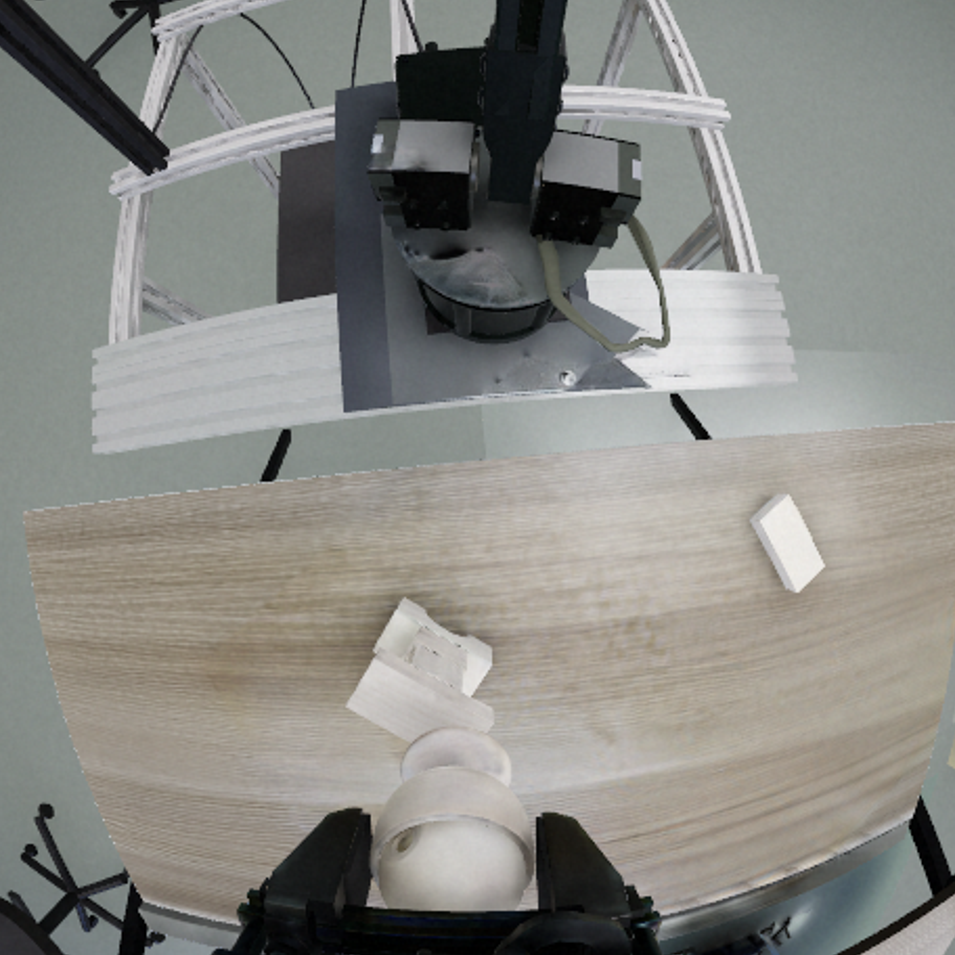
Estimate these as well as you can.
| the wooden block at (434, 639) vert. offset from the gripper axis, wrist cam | 38 millimeters up |
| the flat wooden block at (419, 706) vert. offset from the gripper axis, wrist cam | 20 millimeters up |
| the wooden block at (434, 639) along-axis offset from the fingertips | 133 millimeters |
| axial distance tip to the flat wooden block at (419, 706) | 75 millimeters |
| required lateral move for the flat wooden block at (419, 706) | left |
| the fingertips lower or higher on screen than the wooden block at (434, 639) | lower |
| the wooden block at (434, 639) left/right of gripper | left |
